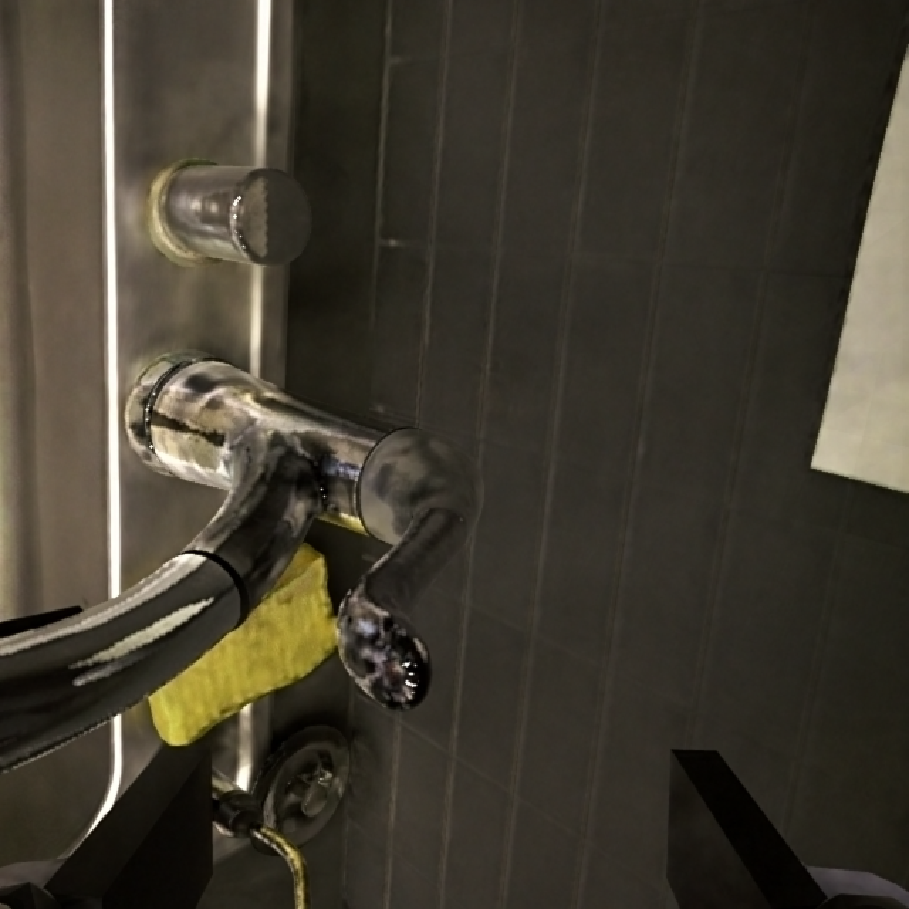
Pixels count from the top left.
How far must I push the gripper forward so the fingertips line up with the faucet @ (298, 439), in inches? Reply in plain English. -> Close to 7.5 in.
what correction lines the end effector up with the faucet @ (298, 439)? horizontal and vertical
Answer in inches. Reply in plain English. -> Just 2.3 in left and 1.6 in up.
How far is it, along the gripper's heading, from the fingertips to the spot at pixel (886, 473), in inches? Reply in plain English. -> Close to 6.7 in.
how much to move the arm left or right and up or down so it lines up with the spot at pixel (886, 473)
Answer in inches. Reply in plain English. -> Needs 6.3 in right and 1.2 in up to point at the spot at pixel (886, 473).
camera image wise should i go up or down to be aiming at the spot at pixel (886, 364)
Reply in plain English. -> I'd say up.
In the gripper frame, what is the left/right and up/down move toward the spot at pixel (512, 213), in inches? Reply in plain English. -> Just 1.2 in right and 5.8 in up.
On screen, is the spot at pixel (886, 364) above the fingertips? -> Yep.
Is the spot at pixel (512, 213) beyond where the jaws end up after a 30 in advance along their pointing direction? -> nope
